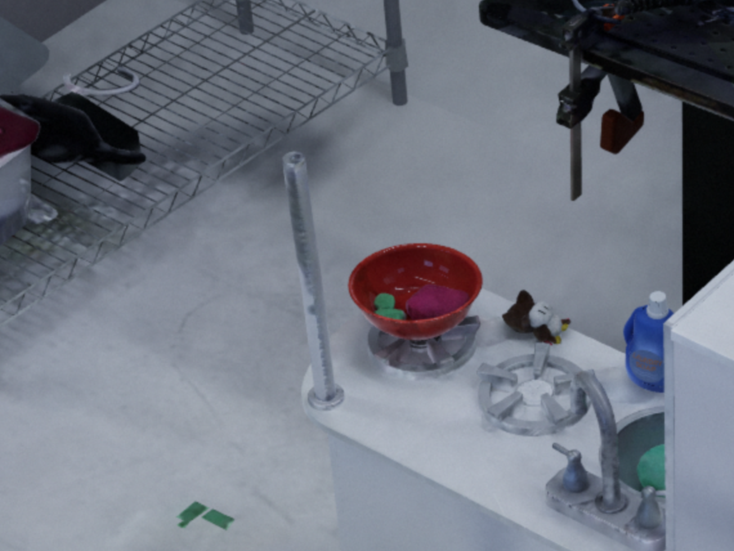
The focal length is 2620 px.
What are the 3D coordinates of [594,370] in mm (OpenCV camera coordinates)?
(268, 112, 3085)

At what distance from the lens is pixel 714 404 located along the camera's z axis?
256.2cm

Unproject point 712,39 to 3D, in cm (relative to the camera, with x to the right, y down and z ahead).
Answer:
(40.2, -27.4, 303.9)

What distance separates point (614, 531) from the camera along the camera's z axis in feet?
9.364

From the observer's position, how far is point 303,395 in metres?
3.090

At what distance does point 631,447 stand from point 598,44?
18.59 inches

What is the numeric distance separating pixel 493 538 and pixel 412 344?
29.2cm

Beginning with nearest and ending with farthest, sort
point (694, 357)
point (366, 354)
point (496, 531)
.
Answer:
point (694, 357) → point (496, 531) → point (366, 354)

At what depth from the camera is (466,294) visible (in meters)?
3.123

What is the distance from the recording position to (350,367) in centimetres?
312.3

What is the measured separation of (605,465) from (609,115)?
522mm

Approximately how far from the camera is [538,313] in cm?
311.9

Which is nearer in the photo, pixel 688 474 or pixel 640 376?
pixel 688 474

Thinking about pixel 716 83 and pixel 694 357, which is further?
pixel 716 83

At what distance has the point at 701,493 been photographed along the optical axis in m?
2.651

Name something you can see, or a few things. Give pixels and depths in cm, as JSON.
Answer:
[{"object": "toy tap spout", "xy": [611, 483], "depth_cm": 285.0}, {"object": "toy tap knob", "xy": [644, 513], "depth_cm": 283.3}]

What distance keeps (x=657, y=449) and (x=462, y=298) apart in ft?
1.014

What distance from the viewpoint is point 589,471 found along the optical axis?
2.950 m
